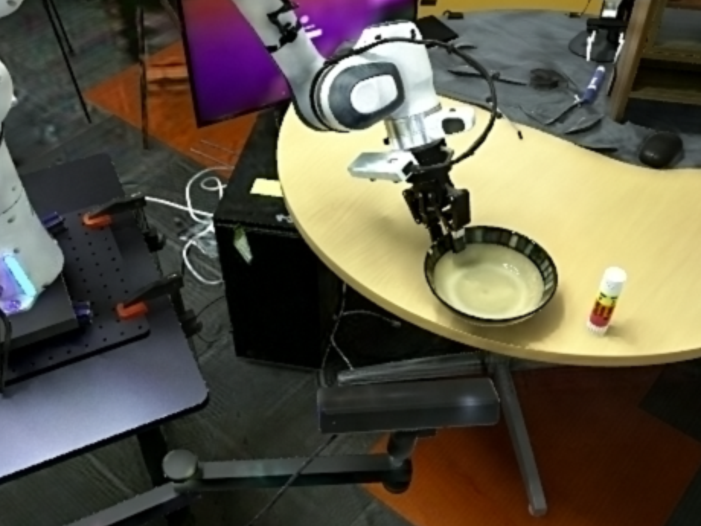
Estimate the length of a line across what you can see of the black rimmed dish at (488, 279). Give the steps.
Real span ≈ 19.5 cm
Edges: (425, 275), (557, 275)
Apparent span = 557 - 425 = 132 px
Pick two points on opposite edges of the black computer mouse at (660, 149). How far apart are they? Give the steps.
Real span ≈ 7.4 cm
Edges: (640, 149), (682, 149)
Apparent span = 682 - 640 = 42 px
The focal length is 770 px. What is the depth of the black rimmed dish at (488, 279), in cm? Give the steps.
Distance = focal length × real span / apparent span = 770 × 19.5 / 132 = 113.8 cm
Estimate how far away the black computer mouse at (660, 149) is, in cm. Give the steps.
Distance = focal length × real span / apparent span = 770 × 7.4 / 42 = 135.7 cm
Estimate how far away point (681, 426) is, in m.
1.875
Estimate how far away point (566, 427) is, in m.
1.884
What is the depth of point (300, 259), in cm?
173.3
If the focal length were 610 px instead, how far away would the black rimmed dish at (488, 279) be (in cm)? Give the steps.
Distance = focal length × real span / apparent span = 610 × 19.5 / 132 = 90.1 cm
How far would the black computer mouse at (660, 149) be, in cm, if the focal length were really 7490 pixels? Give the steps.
Distance = focal length × real span / apparent span = 7490 × 7.4 / 42 = 1319.7 cm
